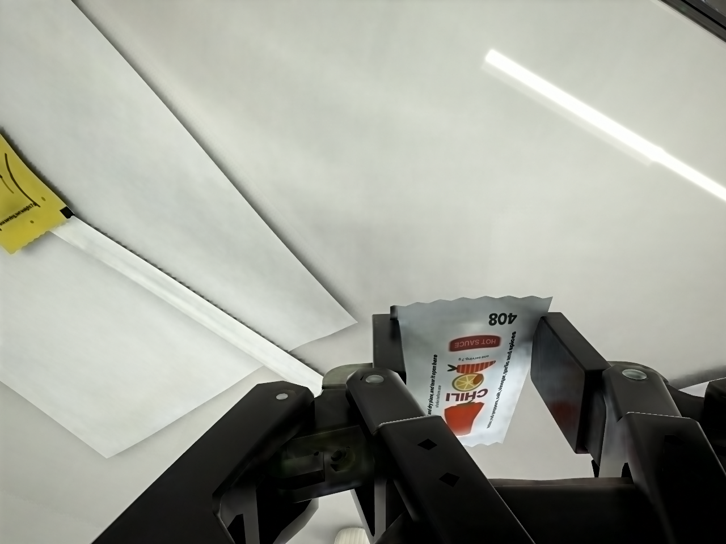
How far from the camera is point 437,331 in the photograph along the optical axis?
16.2 centimetres

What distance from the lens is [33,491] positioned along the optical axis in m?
0.358

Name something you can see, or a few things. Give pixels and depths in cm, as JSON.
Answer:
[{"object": "white wrapped stick", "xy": [302, 372], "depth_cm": 27.1}]

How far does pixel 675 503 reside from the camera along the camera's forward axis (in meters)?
0.079

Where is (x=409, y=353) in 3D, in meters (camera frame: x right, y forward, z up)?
(0.013, 0.169, -0.023)

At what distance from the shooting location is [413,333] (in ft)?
0.533

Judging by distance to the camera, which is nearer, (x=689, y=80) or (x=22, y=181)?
(x=689, y=80)

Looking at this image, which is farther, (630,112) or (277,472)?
(630,112)

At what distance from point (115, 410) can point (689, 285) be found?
272 millimetres

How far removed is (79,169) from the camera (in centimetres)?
22.7

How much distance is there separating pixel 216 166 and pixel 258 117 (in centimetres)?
2.4

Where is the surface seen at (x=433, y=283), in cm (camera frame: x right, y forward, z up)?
(2.9, 24.1, -0.5)

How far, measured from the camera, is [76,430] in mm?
312

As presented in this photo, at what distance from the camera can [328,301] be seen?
24.3 centimetres

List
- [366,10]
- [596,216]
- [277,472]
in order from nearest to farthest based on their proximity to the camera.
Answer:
[277,472] < [366,10] < [596,216]

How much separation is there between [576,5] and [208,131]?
0.427ft

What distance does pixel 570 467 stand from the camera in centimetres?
29.4

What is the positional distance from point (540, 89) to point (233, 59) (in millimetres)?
103
